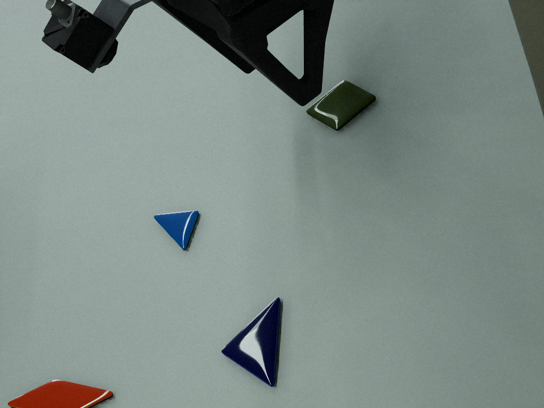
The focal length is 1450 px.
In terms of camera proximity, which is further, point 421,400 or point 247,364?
point 247,364

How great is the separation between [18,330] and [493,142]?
0.282 m

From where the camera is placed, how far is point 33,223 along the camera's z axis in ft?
2.880

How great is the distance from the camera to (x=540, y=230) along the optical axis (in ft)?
2.348

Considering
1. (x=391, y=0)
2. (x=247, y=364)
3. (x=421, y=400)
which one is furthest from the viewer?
(x=391, y=0)

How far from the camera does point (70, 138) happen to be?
928 millimetres

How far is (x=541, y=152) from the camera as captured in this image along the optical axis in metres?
0.755

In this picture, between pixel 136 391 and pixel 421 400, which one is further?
pixel 136 391

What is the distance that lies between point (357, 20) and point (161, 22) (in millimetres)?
153

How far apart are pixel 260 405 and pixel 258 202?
0.147 m

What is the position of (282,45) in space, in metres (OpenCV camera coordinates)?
(0.007, -0.099, 0.912)

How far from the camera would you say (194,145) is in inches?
34.36

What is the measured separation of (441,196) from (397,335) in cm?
9.3

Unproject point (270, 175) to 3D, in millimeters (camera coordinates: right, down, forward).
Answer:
(-1, -16, 825)

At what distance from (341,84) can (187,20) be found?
0.107 metres

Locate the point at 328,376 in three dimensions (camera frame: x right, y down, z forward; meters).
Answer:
(0.027, 0.083, 0.700)

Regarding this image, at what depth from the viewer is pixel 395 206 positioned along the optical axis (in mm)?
768

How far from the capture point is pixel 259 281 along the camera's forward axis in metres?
0.766

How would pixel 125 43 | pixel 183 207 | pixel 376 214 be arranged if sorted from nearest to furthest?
1. pixel 376 214
2. pixel 183 207
3. pixel 125 43

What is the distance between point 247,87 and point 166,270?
150 millimetres

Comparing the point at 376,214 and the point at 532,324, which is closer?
the point at 532,324

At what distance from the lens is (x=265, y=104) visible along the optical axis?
34.46 inches

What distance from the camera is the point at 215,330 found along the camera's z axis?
75.2 centimetres
